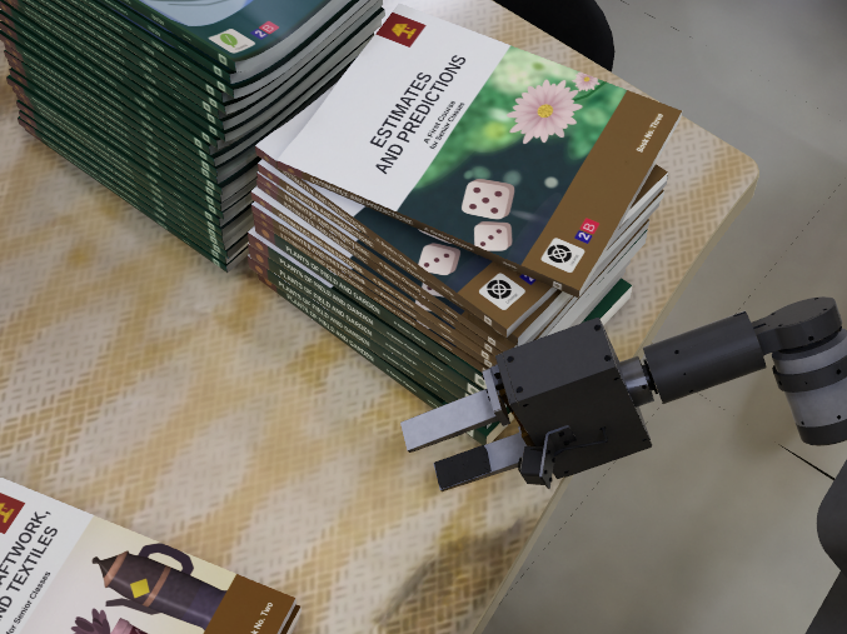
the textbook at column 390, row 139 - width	0.9 feet.
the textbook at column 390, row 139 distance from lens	4.1 feet.
